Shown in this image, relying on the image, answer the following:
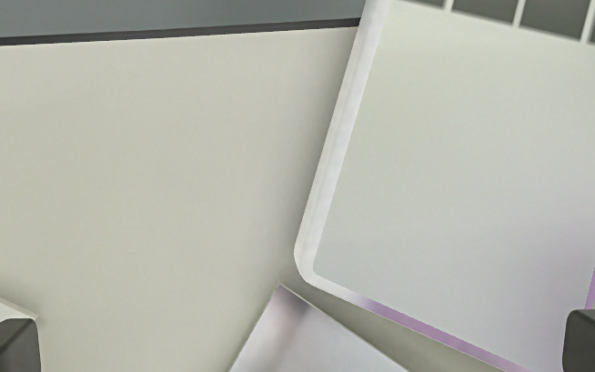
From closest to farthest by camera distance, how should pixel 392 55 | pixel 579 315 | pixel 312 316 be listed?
pixel 579 315, pixel 392 55, pixel 312 316

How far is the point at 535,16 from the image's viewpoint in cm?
15.5

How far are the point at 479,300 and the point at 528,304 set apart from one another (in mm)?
11

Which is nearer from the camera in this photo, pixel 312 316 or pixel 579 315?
pixel 579 315

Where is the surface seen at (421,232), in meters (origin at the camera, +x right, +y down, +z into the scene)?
(0.027, 0.010, 0.157)

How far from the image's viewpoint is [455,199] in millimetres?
157

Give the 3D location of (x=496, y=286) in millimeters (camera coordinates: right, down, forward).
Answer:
(43, 22, 160)

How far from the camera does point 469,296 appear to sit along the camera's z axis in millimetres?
159

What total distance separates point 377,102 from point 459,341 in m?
0.055

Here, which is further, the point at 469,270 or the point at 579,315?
the point at 469,270

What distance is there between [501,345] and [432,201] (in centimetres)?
3.5

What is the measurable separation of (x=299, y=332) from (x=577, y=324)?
7.8 cm

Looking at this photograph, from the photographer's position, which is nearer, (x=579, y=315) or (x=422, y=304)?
(x=579, y=315)

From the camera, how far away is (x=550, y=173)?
15.8 cm

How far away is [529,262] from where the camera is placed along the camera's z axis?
0.524 ft

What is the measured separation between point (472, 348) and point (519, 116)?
51 millimetres

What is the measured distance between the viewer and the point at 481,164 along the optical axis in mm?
157

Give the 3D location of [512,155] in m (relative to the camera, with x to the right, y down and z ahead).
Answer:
(0.046, -0.007, 0.157)

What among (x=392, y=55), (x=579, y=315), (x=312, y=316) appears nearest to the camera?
(x=579, y=315)

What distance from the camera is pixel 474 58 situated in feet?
0.509

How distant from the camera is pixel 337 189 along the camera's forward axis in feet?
0.509

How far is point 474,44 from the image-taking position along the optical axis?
15.5cm

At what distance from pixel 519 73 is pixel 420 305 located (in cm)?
5.4
